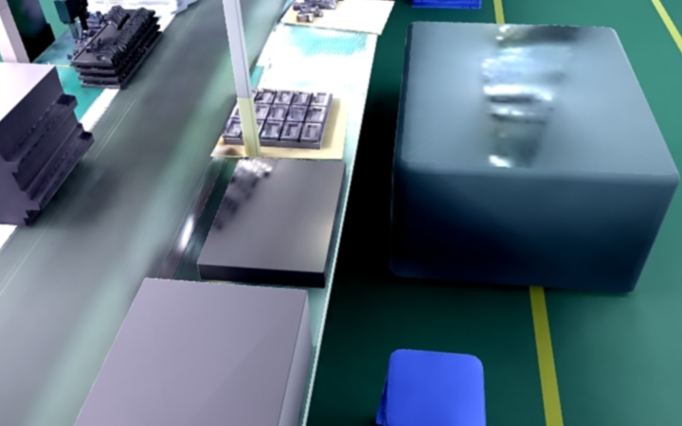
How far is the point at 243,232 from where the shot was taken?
1.778 meters

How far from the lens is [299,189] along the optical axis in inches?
75.33

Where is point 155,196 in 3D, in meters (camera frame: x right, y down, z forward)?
(-0.585, -0.052, 2.012)

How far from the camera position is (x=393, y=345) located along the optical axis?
250.3 cm

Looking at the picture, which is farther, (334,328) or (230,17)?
(334,328)

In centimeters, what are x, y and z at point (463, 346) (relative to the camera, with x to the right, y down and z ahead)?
(48.2, 52.2, 249.0)

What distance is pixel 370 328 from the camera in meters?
2.570

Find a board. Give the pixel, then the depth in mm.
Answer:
(357, 20), 2911 mm

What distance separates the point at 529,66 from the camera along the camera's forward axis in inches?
113.63

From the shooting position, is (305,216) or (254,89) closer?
(305,216)

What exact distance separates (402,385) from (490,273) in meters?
0.961

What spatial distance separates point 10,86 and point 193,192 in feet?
1.971

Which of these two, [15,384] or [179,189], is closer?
[15,384]

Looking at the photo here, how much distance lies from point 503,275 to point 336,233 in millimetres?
1078

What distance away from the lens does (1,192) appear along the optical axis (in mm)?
1834

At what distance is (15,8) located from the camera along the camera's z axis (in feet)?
9.011

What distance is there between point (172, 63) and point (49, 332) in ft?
4.623

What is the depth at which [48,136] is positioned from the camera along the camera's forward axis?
1.888m
